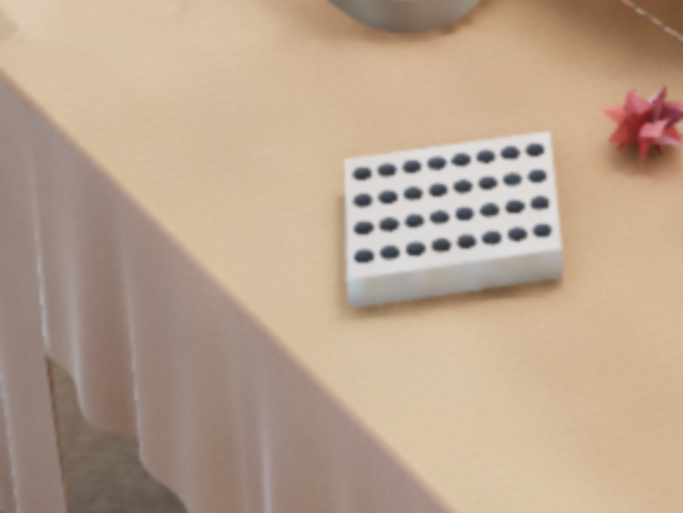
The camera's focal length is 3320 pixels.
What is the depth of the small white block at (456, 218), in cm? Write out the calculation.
True size: about 12.4 cm
Endpoints: (345, 234), (557, 205)
Size in pixels = sqrt((557 - 345)^2 + (234 - 205)^2) = 214 px
Depth = focal length * true size / size in pixels = 3320 * 12.4 / 214 = 192.4 cm
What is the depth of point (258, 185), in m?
1.988
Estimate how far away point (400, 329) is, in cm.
188.3
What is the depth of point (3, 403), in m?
2.312
